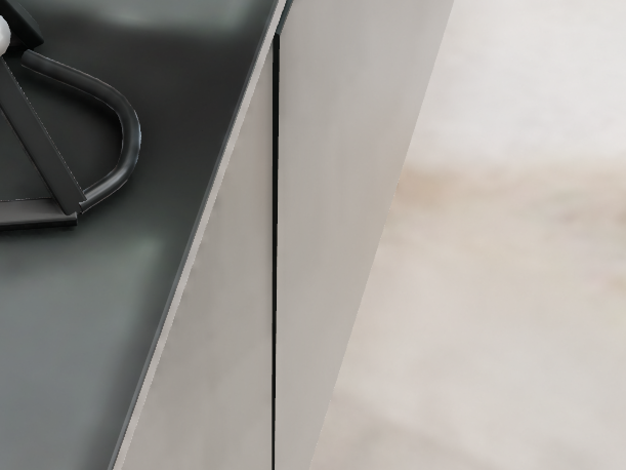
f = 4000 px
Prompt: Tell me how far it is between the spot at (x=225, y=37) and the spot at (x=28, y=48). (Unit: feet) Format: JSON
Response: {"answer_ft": 0.2}

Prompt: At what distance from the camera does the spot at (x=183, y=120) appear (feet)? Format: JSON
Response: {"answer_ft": 4.3}

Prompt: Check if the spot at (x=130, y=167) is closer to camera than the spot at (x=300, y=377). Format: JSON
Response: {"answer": true}

